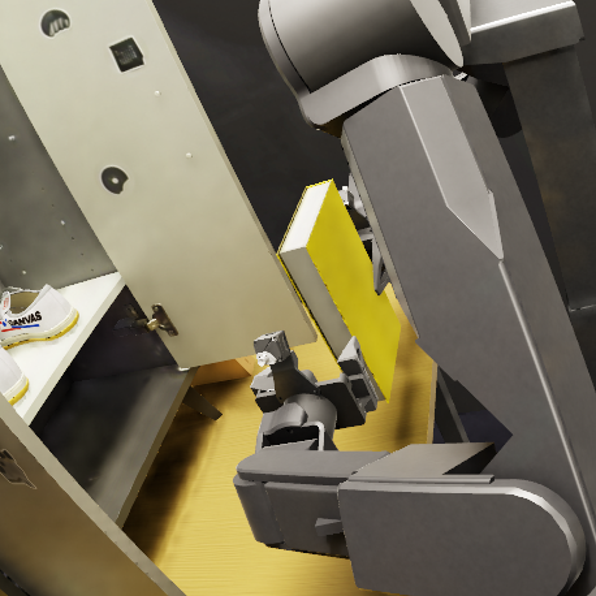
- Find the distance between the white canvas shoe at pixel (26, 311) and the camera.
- Approximately 91.9 cm.
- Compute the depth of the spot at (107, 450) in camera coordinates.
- Estimated at 101.9 cm.
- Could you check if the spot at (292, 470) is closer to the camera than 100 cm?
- Yes
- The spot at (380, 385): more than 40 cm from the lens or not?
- Yes
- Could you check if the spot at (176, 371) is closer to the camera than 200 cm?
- Yes
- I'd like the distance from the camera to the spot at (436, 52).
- Looks like 41.1 cm.
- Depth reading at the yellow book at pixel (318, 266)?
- 76.0 cm.
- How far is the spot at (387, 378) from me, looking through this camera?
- Roughly 88.6 cm.
